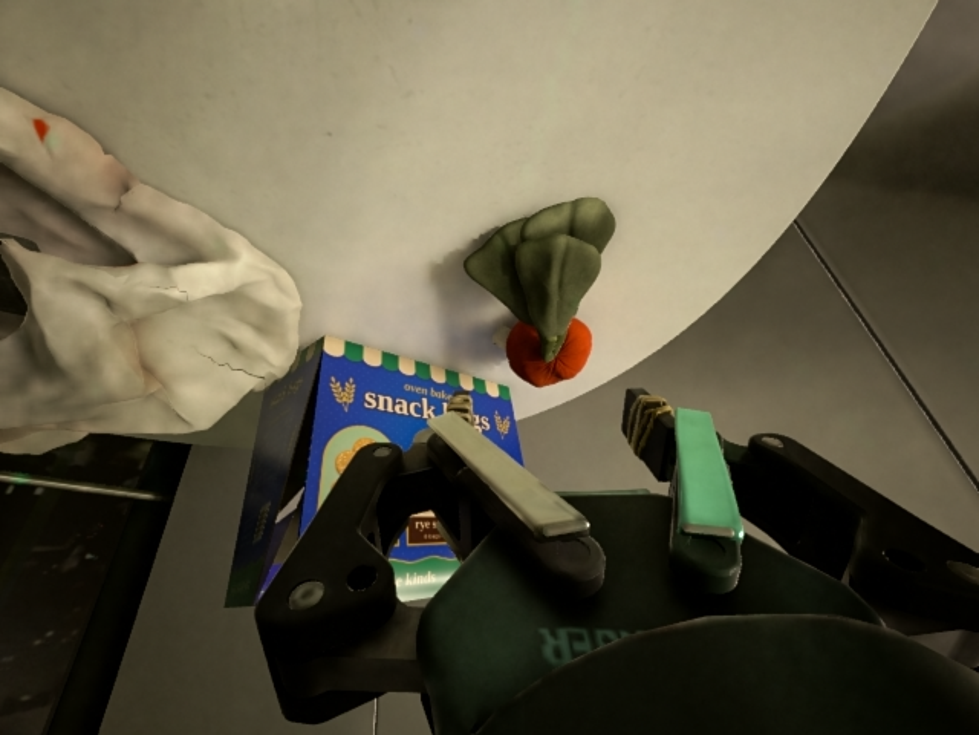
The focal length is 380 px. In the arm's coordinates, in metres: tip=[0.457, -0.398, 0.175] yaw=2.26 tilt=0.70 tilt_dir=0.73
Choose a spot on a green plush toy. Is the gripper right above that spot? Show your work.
Green plush toy: at (523, 274)
Spot straight below the gripper: (511, 185)
Offset right in the picture ~ 0.009 m
Offset up in the picture ~ -0.046 m
Picture right, in the arm's axes = (cos(yaw), sin(yaw)) = (cos(2.26), sin(2.26)) = (-0.636, 0.772)
Picture up, in the arm's axes = (-sin(yaw), cos(yaw)) = (-0.772, -0.636)
Move = offset right * picture right + offset up * picture up = 0.009 * (-0.636, 0.772) + (-0.046) * (-0.772, -0.636) = (0.030, 0.036) m
New position = tip + move = (0.457, -0.398) + (0.030, 0.036) = (0.487, -0.362) m
Length of the move = sqrt(0.030**2 + 0.036**2) = 0.047 m
Lined up (within 0.02 m)? 0.047 >= 0.02, so no
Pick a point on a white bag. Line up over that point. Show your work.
White bag: at (118, 290)
Spot straight below the gripper: (511, 185)
Offset right in the picture ~ -0.245 m
Offset up in the picture ~ -0.026 m
Picture right, in the arm's axes = (cos(yaw), sin(yaw)) = (cos(2.26), sin(2.26)) = (-0.636, 0.772)
Picture up, in the arm's axes = (-sin(yaw), cos(yaw)) = (-0.772, -0.636)
Move = offset right * picture right + offset up * picture up = -0.245 * (-0.636, 0.772) + (-0.026) * (-0.772, -0.636) = (0.176, -0.173) m
New position = tip + move = (0.457, -0.398) + (0.176, -0.173) = (0.633, -0.571) m
Length of the move = sqrt(0.176**2 + (-0.173)**2) = 0.247 m
Already lined up (within 0.02 m)? 0.247 >= 0.02, so no
